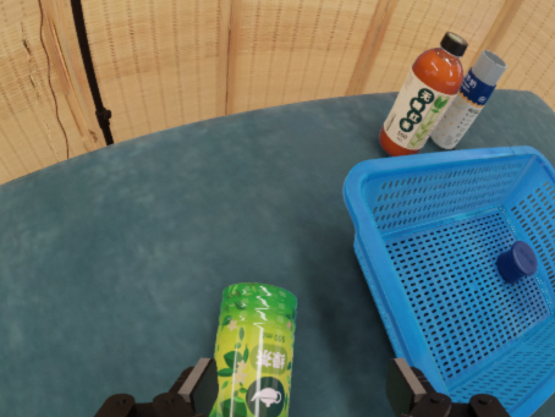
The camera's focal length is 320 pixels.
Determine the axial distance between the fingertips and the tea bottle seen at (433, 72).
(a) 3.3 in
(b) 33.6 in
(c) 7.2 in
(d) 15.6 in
(c)
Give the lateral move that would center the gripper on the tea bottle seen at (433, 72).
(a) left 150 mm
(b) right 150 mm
(b)
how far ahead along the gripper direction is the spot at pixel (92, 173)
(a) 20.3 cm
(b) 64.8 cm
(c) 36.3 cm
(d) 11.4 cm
(a)
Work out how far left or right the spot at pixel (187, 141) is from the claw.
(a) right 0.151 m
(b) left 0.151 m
(b)
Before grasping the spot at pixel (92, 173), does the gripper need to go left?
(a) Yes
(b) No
(a)
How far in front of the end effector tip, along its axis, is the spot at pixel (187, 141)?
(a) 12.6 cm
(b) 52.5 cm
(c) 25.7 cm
(c)
